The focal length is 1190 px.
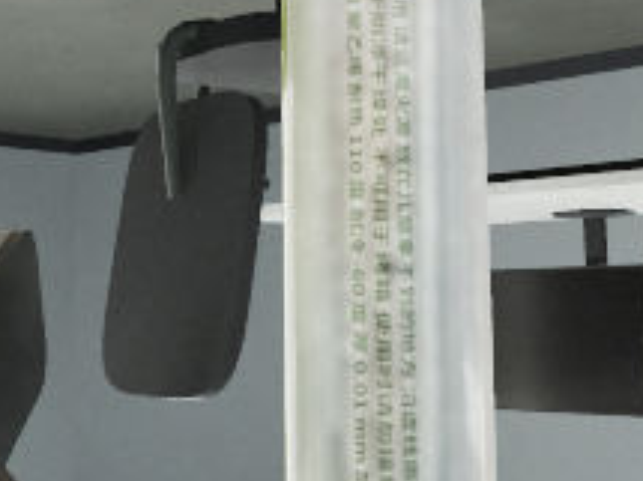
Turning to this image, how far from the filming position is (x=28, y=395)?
0.486 ft

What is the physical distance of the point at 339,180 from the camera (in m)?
0.21

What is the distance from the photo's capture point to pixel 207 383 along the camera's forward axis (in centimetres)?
203.8

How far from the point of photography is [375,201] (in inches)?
8.09

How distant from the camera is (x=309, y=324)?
0.21 meters

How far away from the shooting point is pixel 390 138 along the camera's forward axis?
0.675ft

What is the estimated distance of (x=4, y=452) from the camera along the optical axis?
13.8 centimetres

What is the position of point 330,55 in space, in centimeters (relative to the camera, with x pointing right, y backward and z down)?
(0.2, -20.9, -3.3)

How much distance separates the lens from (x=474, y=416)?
8.24 inches

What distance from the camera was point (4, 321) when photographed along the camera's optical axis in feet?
0.45
